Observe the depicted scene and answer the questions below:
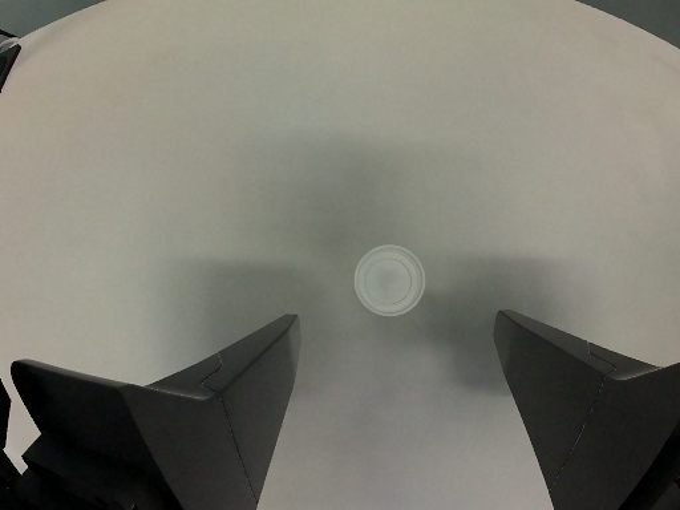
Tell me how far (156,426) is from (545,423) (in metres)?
0.083

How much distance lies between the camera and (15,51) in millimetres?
208

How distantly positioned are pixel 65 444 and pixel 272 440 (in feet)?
0.169

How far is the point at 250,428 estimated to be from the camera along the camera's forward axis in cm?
6.6

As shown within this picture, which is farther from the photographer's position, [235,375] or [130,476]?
[235,375]

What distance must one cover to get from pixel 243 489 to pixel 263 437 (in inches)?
0.56

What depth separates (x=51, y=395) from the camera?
3.5 cm

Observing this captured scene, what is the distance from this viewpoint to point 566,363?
0.063 m

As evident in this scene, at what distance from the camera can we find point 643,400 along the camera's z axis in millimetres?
39

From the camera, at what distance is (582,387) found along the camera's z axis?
0.185 feet

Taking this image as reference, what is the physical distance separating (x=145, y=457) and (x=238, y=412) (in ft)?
0.085

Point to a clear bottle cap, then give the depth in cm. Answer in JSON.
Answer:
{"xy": [383, 288], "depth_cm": 15.4}

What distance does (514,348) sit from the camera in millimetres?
86

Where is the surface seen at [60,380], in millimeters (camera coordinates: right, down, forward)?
(-37, 17, 34)

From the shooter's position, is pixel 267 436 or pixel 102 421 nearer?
pixel 102 421

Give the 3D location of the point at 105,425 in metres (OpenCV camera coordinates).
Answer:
(-0.031, 0.023, 0.035)

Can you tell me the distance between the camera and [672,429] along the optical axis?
31 millimetres

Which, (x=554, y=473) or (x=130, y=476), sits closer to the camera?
(x=130, y=476)
